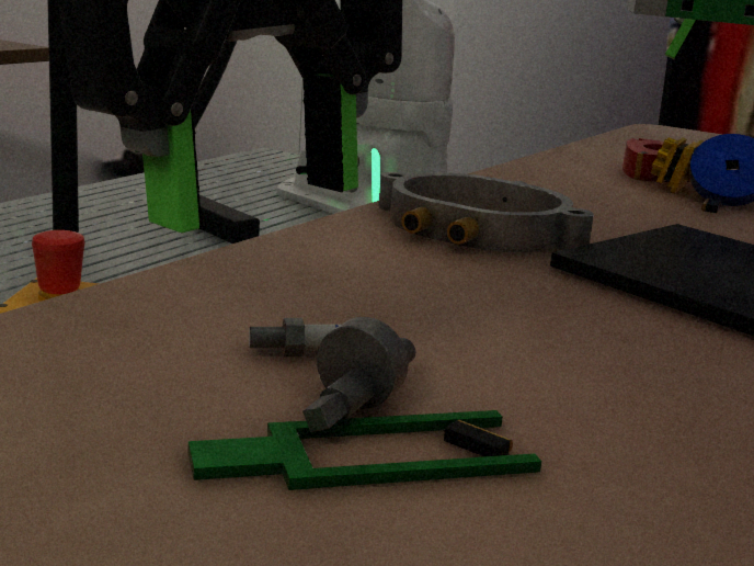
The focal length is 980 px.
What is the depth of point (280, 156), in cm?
147.8
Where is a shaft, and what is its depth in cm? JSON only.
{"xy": [360, 369], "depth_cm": 40.0}
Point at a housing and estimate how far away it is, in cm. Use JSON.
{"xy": [468, 222], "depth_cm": 62.8}
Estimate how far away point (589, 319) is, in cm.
52.5
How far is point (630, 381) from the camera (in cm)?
45.0
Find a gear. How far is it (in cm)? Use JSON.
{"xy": [675, 157], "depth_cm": 82.4}
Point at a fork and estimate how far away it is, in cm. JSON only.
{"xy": [215, 455], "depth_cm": 35.4}
